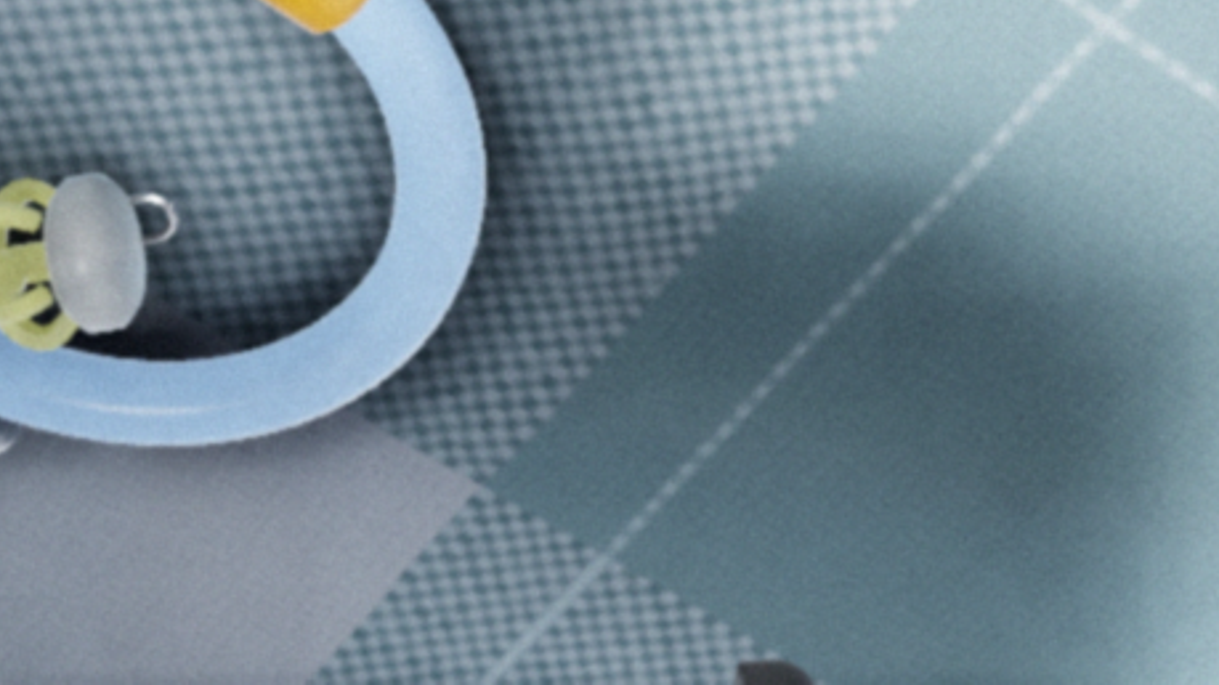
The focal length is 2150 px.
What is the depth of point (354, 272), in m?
0.170
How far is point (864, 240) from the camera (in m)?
0.170
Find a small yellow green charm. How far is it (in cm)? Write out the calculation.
Location: (94, 219)
Endpoints: (38, 180), (51, 350)
Size in pixels = √((51 − 38)² + (350 − 180)²) = 170 px
Real size ≈ 1.3 cm
Depth = focal length × real size / size in pixels = 2150 × 1.3 / 170 = 16.4 cm
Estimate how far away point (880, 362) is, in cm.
17.6
